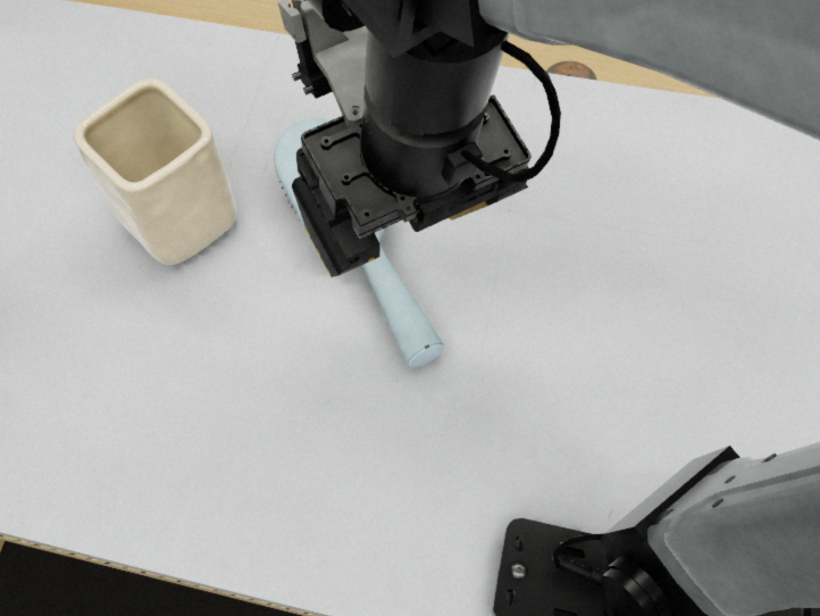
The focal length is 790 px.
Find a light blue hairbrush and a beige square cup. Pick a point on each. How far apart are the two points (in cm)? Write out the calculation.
Light blue hairbrush: pixel (406, 331), depth ≈ 57.1 cm
Beige square cup: pixel (194, 206), depth ≈ 58.5 cm
Gap across the image ≈ 18.2 cm
Depth gap = 58.5 − 57.1 = 1.4 cm
Straight-line distance = √(gap across the image² + depth gap²) = √(18.2² + 1.4²) = 18.3 cm
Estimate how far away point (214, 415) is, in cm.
58.1
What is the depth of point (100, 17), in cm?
74.3
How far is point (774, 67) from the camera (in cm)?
17.7
